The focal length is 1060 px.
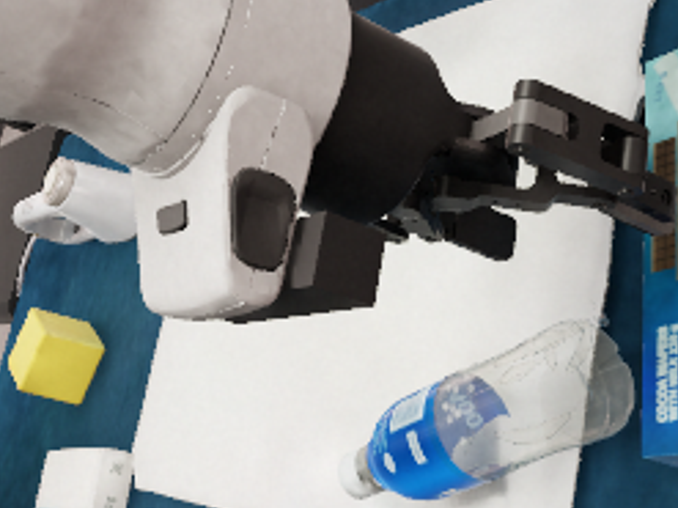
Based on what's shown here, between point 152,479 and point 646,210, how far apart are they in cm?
65.5

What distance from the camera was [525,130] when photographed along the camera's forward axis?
14.29 inches

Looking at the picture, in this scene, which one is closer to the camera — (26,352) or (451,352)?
(451,352)

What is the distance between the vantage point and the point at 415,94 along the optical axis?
37.5cm

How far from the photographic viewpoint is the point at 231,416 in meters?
0.88

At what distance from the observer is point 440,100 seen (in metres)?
0.38

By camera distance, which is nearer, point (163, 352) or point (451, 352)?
point (451, 352)

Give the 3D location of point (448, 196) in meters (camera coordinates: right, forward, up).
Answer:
(0.042, 0.404, 0.022)

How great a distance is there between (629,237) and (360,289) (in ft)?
0.99

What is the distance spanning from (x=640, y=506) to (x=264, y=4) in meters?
0.34

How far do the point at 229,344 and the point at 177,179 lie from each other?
1.878 ft

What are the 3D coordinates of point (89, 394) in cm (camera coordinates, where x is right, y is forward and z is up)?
(-27.0, 114.2, -15.1)

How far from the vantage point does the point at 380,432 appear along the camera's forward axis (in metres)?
0.62

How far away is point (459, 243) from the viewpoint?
1.601 ft

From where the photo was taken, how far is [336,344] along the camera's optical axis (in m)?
0.79

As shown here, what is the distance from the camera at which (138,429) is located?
1014mm

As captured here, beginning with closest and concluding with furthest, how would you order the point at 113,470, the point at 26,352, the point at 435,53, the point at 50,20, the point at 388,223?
the point at 50,20 < the point at 388,223 < the point at 435,53 < the point at 113,470 < the point at 26,352
